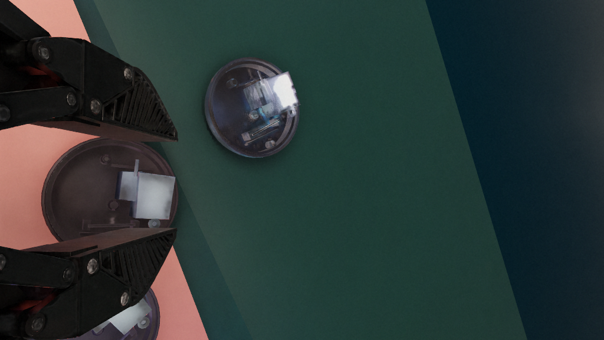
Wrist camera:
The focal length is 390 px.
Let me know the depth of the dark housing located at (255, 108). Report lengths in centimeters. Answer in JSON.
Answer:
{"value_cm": 25.3}
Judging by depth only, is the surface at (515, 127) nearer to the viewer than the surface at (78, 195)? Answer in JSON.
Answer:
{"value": false}
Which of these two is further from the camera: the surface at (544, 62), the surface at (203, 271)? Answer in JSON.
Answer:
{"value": "surface at (544, 62)"}
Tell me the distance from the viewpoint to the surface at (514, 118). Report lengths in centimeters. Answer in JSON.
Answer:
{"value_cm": 44.1}
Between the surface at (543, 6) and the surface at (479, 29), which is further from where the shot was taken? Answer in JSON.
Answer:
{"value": "surface at (543, 6)"}
